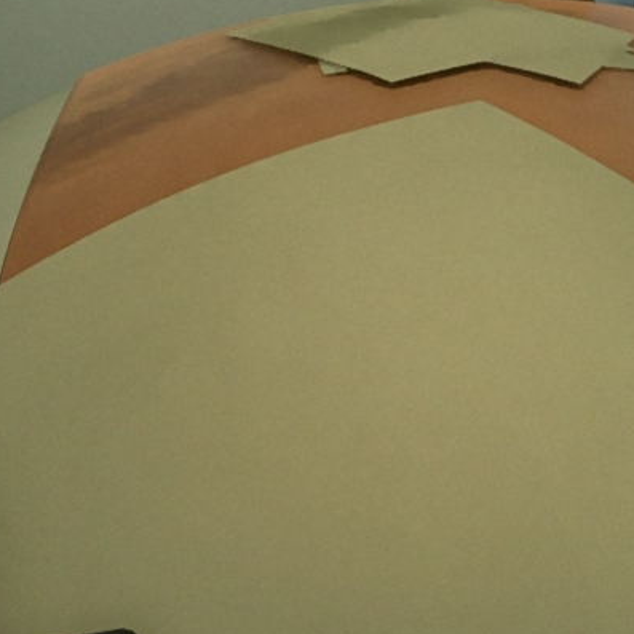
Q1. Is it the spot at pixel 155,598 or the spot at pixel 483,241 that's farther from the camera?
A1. the spot at pixel 483,241

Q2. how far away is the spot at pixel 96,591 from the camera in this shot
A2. ~87 millimeters

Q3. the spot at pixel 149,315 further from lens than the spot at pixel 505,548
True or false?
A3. true

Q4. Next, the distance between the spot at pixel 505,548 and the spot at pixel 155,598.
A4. ~74 millimeters

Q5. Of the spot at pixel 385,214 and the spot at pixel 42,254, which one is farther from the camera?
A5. the spot at pixel 42,254

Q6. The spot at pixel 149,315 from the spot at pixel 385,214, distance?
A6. ~85 millimeters

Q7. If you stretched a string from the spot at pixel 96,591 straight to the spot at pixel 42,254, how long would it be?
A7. ~152 millimeters

